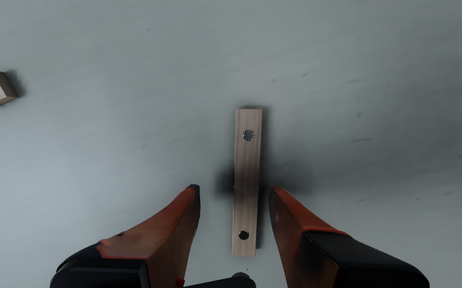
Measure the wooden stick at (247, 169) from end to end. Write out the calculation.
Real span: about 10.8 cm
Endpoints: (245, 256), (249, 108)
Apparent span = sqrt((249 - 245)^2 + (256 - 108)^2) = 148 px
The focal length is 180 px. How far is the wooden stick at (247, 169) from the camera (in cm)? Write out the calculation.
Depth = focal length * real span / apparent span = 180 * 10.8 / 148 = 13.1 cm
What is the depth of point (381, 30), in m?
0.119
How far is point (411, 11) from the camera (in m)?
0.117
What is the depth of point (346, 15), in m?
0.117
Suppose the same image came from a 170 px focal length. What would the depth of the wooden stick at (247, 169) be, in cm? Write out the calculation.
Depth = focal length * real span / apparent span = 170 * 10.8 / 148 = 12.4 cm
